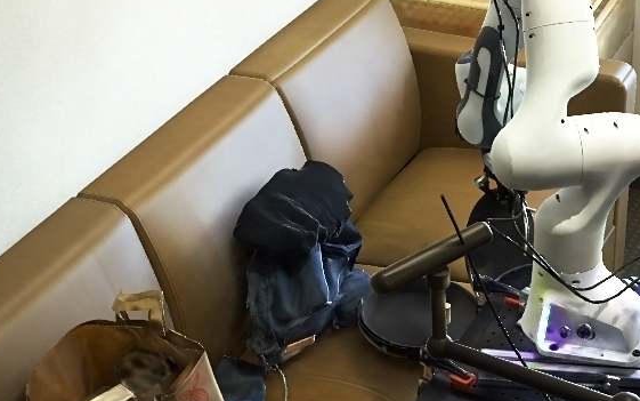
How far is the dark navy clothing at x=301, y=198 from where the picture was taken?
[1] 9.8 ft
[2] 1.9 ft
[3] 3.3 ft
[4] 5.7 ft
[1] 9.8 ft
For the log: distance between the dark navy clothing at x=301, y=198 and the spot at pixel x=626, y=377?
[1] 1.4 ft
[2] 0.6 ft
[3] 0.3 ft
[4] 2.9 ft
[4] 2.9 ft
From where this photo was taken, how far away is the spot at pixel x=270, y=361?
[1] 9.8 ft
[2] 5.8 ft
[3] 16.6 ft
[1] 9.8 ft
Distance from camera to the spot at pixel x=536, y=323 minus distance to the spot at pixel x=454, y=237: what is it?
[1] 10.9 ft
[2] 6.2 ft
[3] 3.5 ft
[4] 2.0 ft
[4] 2.0 ft
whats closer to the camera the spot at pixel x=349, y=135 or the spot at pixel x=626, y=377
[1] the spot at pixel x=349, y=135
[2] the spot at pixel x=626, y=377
[2] the spot at pixel x=626, y=377
